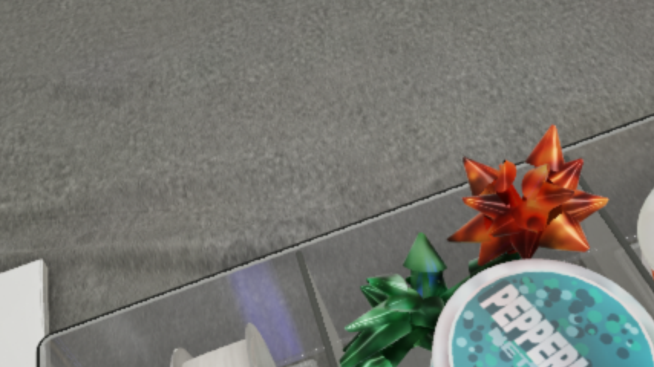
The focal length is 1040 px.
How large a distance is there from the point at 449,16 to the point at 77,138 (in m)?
0.228

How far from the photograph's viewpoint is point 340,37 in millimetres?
610

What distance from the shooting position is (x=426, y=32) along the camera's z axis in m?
0.589

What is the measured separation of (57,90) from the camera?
652mm

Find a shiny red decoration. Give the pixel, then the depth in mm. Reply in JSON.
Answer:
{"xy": [515, 219], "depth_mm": 381}

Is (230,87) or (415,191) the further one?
(230,87)

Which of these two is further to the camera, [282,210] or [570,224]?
[282,210]

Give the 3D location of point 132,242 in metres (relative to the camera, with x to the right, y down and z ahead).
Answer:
(-0.098, 0.030, 0.520)

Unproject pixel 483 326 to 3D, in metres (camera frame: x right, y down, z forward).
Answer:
(0.052, 0.048, 0.353)

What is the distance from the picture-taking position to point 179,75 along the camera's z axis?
0.626m

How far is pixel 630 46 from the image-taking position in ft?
1.752

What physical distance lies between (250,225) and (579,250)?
18.7 cm

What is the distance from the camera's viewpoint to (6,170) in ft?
1.974

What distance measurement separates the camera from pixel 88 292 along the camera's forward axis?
508 millimetres

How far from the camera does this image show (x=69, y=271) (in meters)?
0.523

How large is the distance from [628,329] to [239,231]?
21.0 cm

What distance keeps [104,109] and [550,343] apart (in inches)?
14.13

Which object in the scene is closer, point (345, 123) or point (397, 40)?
point (345, 123)
